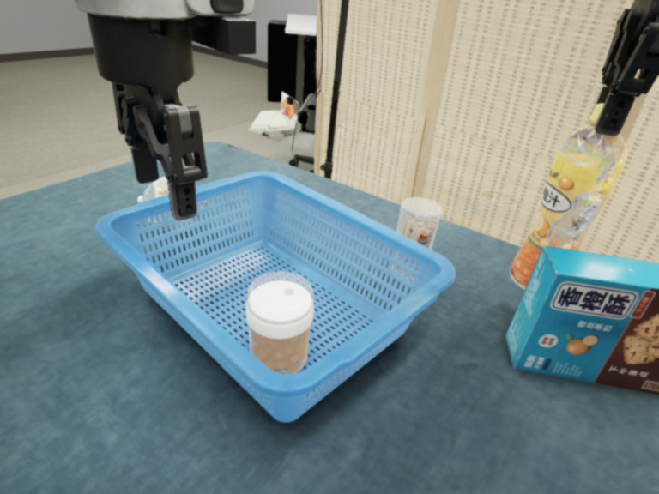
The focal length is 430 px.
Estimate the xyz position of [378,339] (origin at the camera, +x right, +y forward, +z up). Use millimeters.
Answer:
(43, 374, -80)

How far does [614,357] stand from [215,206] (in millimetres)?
520

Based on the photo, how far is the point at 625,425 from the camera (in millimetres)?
446

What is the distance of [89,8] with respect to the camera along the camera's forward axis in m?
0.304

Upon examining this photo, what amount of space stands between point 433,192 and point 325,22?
0.701m

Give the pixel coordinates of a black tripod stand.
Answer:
(340, 40)

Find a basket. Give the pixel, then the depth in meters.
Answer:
(259,380), 0.326 meters

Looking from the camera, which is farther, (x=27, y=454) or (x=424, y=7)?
(x=424, y=7)

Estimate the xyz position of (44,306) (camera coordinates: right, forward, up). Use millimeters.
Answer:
(-346, 525, -72)

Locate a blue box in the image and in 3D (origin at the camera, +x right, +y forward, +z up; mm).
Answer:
[618,329], at (299, 448, -86)

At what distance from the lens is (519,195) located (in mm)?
1220

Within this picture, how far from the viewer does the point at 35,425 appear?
0.395 meters

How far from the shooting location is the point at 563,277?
42.7 cm

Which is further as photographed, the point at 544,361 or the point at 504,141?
the point at 504,141

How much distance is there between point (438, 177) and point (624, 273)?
98.9cm

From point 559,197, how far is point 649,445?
262 mm

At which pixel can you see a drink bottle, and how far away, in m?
(595, 171), 0.438 m

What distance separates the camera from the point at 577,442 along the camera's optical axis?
425 mm

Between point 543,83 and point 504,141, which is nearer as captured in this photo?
point 543,83

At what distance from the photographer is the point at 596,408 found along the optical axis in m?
0.461

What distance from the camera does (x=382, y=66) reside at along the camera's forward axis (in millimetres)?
1402
